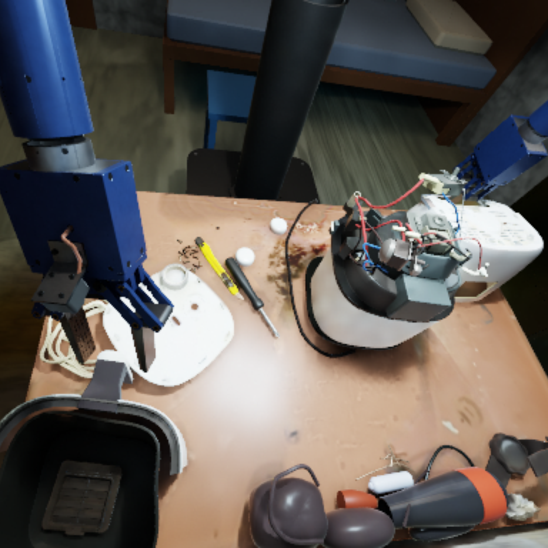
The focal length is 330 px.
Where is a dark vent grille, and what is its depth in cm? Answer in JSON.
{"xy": [82, 497], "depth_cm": 41.7}
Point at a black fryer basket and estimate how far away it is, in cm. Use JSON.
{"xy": [27, 467], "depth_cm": 39.6}
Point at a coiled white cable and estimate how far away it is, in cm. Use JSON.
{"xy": [73, 367], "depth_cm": 49.5}
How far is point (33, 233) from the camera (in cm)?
24.4
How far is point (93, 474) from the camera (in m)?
0.43
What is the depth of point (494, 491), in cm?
45.6
